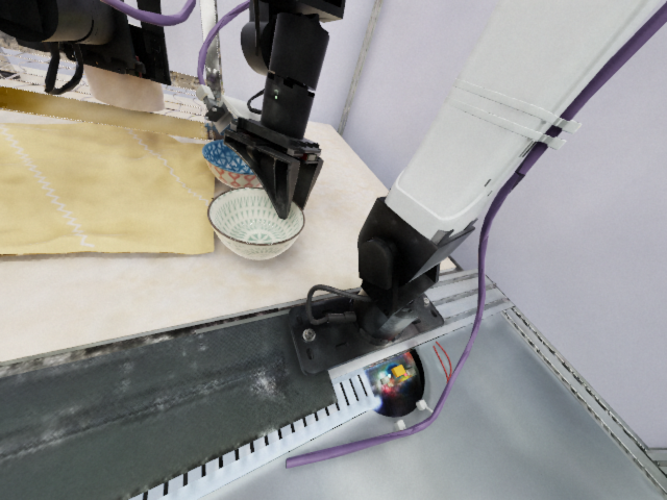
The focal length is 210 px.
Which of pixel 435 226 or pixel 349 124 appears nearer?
pixel 435 226

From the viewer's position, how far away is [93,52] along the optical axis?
24.3 cm

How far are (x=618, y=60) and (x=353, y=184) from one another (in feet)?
1.491

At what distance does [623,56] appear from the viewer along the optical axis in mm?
101

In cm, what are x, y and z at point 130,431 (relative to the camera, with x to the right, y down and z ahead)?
(-15.2, 13.7, 16.1)

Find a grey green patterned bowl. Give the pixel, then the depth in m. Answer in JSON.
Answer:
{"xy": [235, 222], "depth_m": 0.308}

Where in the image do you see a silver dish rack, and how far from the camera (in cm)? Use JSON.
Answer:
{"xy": [121, 118], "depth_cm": 33.5}

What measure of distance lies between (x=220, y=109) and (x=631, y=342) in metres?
0.626

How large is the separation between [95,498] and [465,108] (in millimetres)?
331

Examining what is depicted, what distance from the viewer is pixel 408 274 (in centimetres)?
17.1

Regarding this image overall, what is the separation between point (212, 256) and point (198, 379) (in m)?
0.146

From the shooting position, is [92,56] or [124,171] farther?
[124,171]

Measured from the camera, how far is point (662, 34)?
0.252 metres

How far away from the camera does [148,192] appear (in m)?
0.310

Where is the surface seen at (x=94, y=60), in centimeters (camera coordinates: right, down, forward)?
(-27.5, -21.7, 24.7)

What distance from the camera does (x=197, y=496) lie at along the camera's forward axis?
0.494 ft

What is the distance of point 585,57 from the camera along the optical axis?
90 millimetres

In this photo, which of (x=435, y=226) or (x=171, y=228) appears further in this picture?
(x=171, y=228)

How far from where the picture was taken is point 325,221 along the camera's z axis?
0.406 metres
